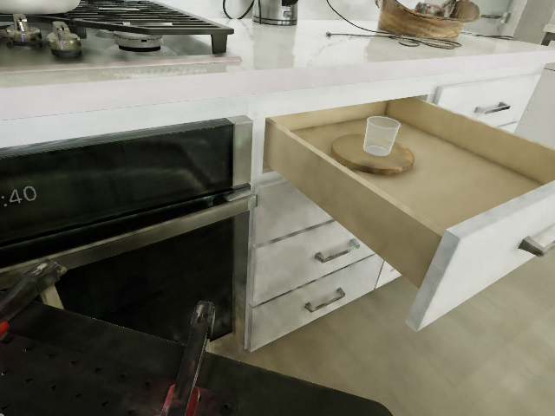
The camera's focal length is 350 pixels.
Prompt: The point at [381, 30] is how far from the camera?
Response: Maybe 116.1 cm.

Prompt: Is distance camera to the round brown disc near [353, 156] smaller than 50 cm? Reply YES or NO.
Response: NO

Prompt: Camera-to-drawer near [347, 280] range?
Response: Around 115.9 cm.

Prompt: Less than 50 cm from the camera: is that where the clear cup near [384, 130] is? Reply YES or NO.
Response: NO

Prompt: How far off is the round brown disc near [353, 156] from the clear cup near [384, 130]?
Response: roughly 7.9 cm

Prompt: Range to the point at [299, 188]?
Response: Roughly 65.7 cm from the viewpoint.

